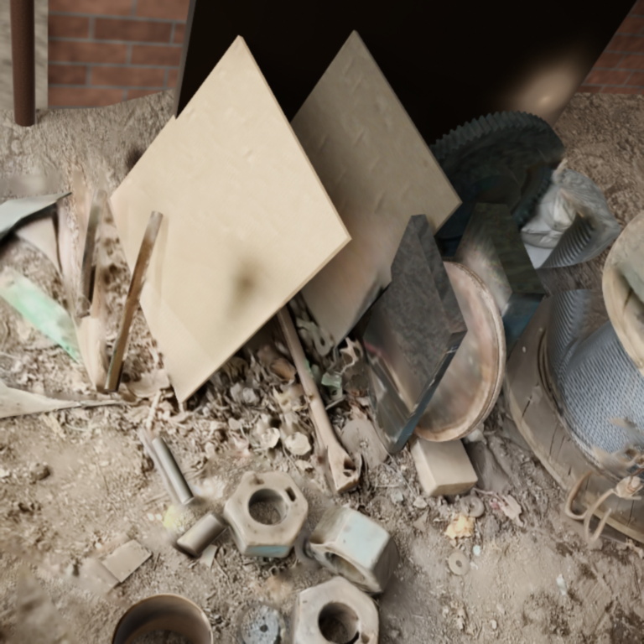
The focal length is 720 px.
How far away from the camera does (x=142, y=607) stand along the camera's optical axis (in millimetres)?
1180

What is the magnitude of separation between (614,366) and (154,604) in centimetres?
114.0

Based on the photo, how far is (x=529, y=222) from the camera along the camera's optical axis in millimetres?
2066

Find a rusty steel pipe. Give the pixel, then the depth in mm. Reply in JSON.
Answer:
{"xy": [178, 605], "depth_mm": 1210}

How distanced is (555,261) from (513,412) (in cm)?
60.2

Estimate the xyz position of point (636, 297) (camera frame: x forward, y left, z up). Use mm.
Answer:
(1512, -659, 52)

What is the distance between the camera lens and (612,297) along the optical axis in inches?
59.01

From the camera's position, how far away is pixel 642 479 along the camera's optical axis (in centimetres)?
176.4

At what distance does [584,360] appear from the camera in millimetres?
1816

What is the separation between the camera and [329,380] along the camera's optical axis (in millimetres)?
1704

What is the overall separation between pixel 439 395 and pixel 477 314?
21.6 cm

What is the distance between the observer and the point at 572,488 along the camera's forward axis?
1.769m

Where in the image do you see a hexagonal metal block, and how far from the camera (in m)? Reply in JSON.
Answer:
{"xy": [364, 627], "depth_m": 1.351}

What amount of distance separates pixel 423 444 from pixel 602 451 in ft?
1.527

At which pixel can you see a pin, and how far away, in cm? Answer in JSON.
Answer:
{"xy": [166, 453], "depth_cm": 154.2}

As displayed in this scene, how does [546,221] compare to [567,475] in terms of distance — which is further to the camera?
[546,221]

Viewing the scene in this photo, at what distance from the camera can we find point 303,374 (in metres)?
1.698

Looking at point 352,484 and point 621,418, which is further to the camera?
point 621,418

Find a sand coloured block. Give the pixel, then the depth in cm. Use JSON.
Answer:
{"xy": [449, 475], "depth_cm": 164.5}

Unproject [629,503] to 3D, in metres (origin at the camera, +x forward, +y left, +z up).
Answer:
(1.790, -0.763, -0.451)

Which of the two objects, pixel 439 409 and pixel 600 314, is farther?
pixel 600 314
